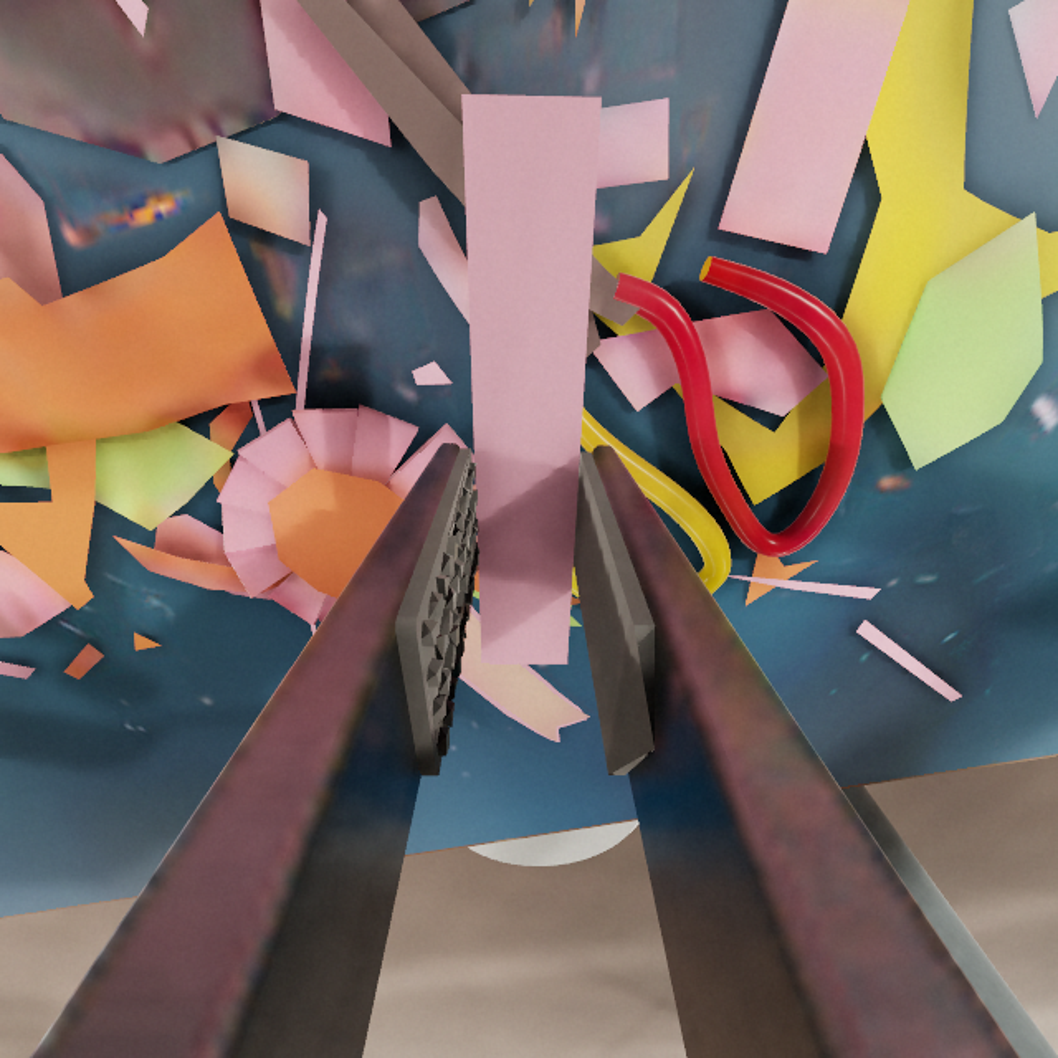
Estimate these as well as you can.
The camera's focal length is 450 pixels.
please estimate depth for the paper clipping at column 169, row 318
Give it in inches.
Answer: It's roughly 4.5in from the lens.
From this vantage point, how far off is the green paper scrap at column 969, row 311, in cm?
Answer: Around 12.1cm.
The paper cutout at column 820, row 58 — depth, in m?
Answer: Roughly 0.099m from the viewpoint.
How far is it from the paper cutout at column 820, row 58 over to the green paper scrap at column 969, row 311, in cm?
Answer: ~7.5cm
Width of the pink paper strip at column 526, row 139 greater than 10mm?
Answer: Yes
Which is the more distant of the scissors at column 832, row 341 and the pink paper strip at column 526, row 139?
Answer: It would be the scissors.
